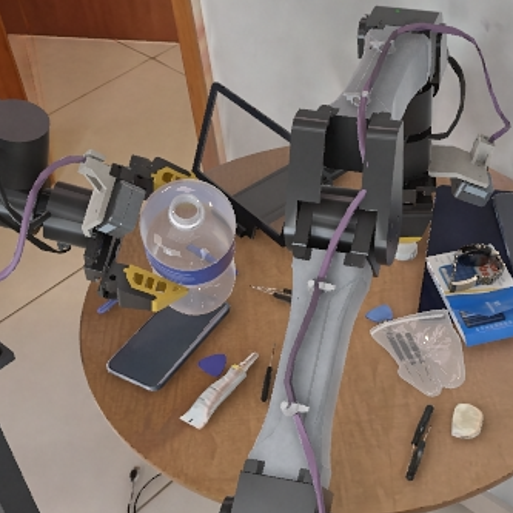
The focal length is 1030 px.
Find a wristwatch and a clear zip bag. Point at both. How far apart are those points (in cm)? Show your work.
Wristwatch: pixel (481, 259), depth ≈ 116.2 cm
Clear zip bag: pixel (421, 347), depth ≈ 110.9 cm
Difference in the image plane ≈ 12.0 cm
Depth difference = 116.2 - 110.9 = 5.3 cm
Straight-line distance = √(difference in the image plane² + depth difference²) = √(12.0² + 5.3²) = 13.1 cm
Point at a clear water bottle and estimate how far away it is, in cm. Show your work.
Position in the image: (187, 238)
Edge pixels: (143, 246), (235, 246)
Size in the image = 235 - 143 = 92 px
Real size ≈ 8.3 cm
Depth = focal length × real size / size in the image = 1030 × 8.3 / 92 = 92.9 cm
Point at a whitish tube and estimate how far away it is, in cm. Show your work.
Position in the image: (233, 378)
Edge pixels: (189, 424), (239, 366)
Size in the image = √((239 - 189)² + (424 - 366)²) = 77 px
Real size ≈ 8.1 cm
Depth = focal length × real size / size in the image = 1030 × 8.1 / 77 = 108.4 cm
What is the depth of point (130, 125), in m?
2.779
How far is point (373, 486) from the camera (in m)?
1.002
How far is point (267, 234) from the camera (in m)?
1.237
